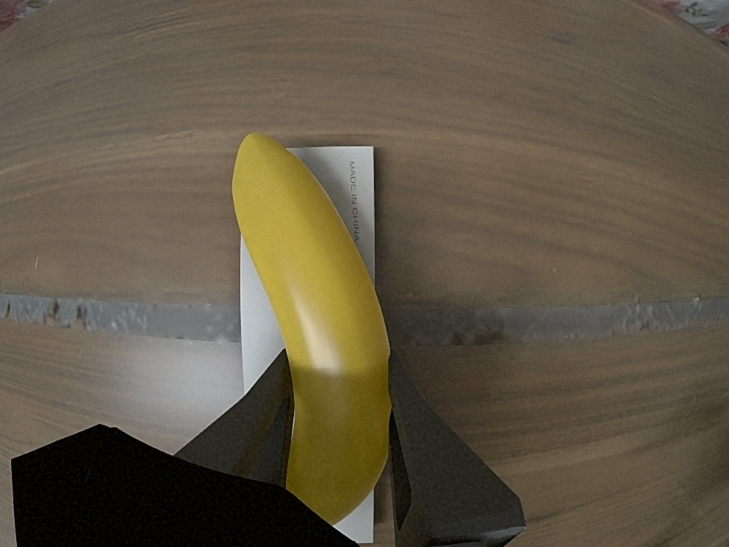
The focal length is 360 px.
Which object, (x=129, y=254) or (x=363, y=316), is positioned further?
(x=129, y=254)

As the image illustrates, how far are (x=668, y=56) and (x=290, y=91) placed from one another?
289 millimetres

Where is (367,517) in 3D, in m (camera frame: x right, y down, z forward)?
(0.002, 0.119, 0.145)

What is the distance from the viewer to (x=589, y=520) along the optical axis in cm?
16.1

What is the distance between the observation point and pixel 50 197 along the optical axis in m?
0.161

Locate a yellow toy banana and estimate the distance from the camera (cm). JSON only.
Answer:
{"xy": [331, 276], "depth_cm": 10.5}

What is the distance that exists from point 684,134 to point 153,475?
0.307m

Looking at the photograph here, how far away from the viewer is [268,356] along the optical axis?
0.147 m

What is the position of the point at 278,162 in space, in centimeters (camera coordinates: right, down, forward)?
(-2.8, -3.6, 10.9)

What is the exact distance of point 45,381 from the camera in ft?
0.518

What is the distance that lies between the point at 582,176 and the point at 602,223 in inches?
1.11

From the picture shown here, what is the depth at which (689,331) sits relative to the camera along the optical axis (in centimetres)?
16.5

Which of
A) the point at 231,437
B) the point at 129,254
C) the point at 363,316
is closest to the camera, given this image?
the point at 231,437

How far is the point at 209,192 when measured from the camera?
16.3 cm

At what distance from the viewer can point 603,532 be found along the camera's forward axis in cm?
16.1

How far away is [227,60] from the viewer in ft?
0.540

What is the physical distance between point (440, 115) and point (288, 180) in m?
0.099
